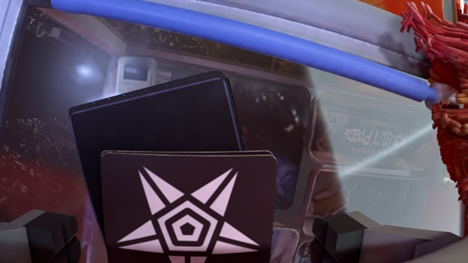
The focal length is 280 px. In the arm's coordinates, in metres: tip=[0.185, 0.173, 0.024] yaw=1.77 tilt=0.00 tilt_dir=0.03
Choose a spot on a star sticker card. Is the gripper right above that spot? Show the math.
Star sticker card: at (241, 153)
Where the gripper would land: (195, 219)
Gap right in the picture ≈ 0.017 m
Gap up in the picture ≈ 0.025 m
Picture right, in the arm's axes = (cos(yaw), sin(yaw)) = (cos(1.77), sin(1.77)) = (-0.198, 0.980)
Picture up, in the arm's axes = (-sin(yaw), cos(yaw)) = (-0.980, -0.198)
Move = gap right × picture right + gap up × picture up = 0.017 × (-0.198, 0.980) + 0.025 × (-0.980, -0.198) = (-0.028, 0.012) m
Target = tip + move = (0.185, 0.173) + (-0.028, 0.012) = (0.157, 0.185) m
Length of the move = √((-0.028)² + 0.012²) = 0.030 m
Lined up (within 0.02 m)? 0.030 ≥ 0.02, so no
